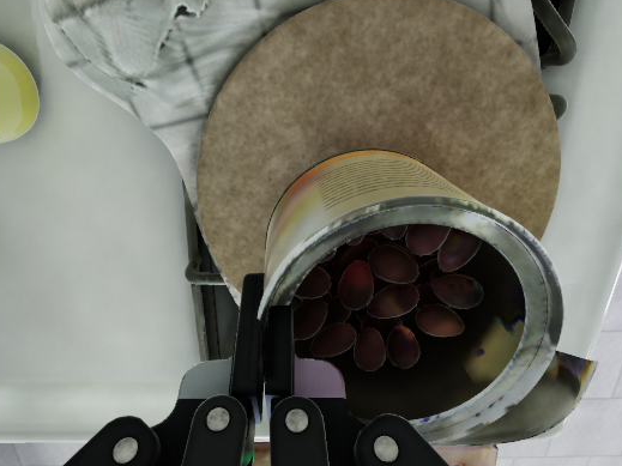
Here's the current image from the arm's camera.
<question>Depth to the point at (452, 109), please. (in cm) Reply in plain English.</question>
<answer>Roughly 18.6 centimeters.</answer>
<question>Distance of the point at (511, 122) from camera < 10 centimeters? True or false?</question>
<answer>false</answer>
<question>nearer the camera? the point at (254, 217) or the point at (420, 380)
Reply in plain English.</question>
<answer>That's the point at (420, 380).</answer>
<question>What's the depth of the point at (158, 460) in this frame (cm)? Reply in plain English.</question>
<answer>Approximately 8.2 centimeters.</answer>
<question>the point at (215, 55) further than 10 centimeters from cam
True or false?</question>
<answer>true</answer>
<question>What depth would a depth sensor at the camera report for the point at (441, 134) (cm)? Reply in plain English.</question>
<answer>Around 19.0 centimeters.</answer>
